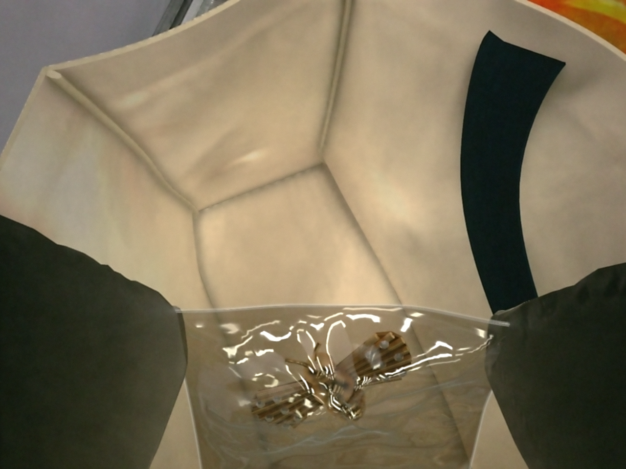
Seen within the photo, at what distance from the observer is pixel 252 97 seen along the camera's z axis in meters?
0.253

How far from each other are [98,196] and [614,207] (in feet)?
0.758

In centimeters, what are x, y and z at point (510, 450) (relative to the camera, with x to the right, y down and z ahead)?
(12.3, 13.4, 28.1)

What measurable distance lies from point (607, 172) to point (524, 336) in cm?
16.1

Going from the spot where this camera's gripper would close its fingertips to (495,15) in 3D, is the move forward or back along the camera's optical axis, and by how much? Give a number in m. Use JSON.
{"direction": "forward", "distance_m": 0.094}

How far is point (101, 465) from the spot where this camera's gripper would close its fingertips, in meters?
0.041

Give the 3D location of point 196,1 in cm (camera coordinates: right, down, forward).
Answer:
(-12.7, -25.4, 49.4)

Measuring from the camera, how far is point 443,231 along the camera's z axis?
0.293 meters

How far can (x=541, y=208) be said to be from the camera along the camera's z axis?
23.2cm

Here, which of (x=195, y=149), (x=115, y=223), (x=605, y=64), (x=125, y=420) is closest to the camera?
(x=125, y=420)

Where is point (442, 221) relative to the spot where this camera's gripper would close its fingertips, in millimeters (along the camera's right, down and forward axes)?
(78, -20, 213)

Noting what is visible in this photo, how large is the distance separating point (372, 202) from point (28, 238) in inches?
12.10

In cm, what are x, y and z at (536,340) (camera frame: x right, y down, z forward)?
(3.1, 1.5, 6.3)

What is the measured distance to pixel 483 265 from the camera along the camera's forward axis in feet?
0.706

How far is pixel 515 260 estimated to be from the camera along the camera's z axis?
196 mm

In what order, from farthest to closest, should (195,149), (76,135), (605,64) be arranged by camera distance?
(195,149) → (76,135) → (605,64)

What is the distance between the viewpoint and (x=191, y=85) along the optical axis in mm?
207

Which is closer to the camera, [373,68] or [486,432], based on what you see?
[373,68]

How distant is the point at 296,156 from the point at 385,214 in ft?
0.302

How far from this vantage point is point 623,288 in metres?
0.046

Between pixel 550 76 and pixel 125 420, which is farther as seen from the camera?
pixel 550 76

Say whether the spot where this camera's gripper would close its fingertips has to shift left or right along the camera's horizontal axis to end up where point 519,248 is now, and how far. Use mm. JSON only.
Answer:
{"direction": "right", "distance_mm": 83}

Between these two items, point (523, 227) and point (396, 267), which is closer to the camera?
point (523, 227)

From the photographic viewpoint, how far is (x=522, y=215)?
0.244 meters

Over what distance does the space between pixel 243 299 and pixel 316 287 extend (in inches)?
2.47

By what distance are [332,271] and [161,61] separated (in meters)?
0.246

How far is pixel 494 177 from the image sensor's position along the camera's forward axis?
0.636 ft
